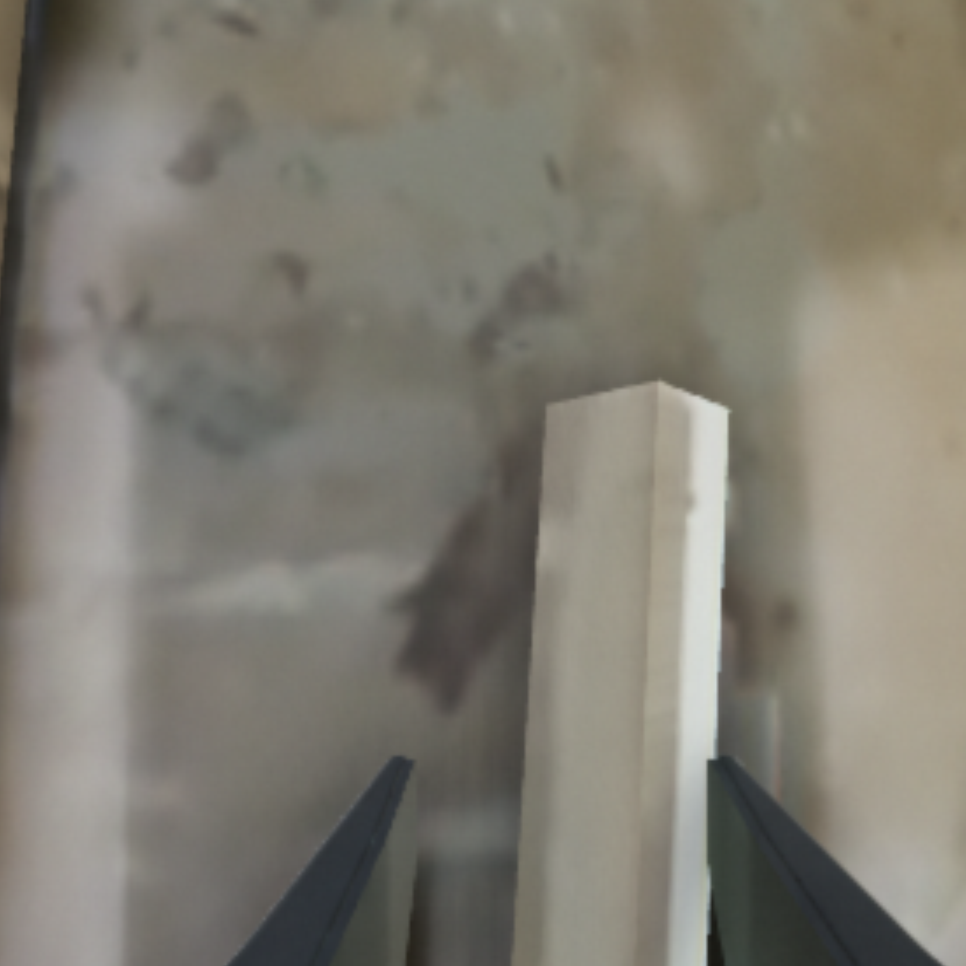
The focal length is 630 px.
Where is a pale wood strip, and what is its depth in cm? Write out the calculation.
Position in the image: (589, 778)
Opposite edges: (525, 748), (706, 760)
Span in the image = √((706 - 525)² + (760 - 748)²) = 181 px
Physical span ≈ 1.9 cm
Depth = focal length × physical span / span in the image = 630 × 1.9 / 181 = 6.6 cm
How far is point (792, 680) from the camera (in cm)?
8.3
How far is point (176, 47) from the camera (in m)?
0.086
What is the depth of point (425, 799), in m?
0.077
